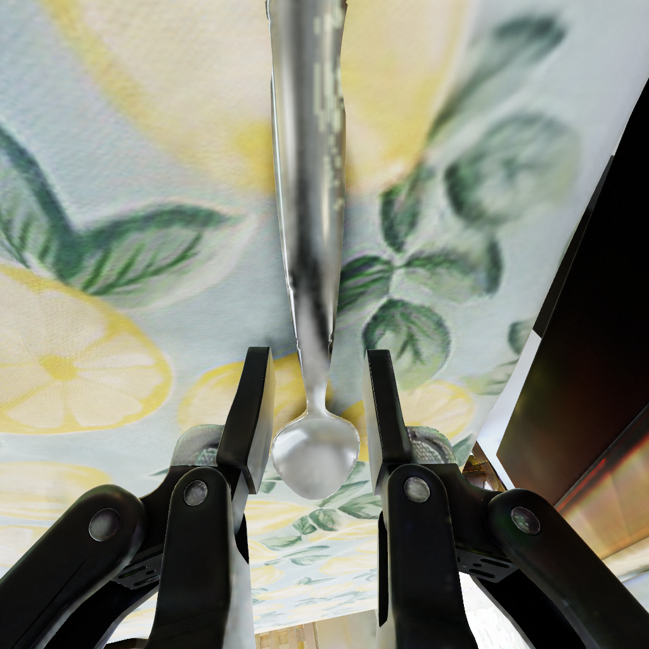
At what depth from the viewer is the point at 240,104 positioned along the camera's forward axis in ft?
0.20

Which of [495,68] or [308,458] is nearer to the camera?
[495,68]

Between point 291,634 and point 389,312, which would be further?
point 291,634

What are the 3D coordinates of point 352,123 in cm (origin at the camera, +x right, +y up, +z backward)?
(0.6, 4.3, -6.7)

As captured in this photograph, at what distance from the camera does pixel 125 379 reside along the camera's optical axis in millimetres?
110

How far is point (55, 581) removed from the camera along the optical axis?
0.178 ft

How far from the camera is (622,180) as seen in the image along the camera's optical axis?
0.430 ft

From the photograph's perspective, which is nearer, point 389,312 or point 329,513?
point 389,312

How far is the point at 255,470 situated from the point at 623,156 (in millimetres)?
181

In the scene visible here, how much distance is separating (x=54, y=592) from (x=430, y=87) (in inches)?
4.61

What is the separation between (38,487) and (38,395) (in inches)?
3.32

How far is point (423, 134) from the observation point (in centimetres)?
7.2

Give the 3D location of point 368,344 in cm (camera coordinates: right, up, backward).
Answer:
(1.6, -0.7, -11.7)

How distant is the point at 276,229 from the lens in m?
0.08

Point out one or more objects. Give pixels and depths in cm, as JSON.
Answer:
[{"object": "silver spoon", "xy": [312, 35], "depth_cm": 5.6}]

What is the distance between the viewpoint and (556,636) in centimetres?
6.5

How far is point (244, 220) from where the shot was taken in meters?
0.08

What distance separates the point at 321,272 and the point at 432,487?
5.5 centimetres
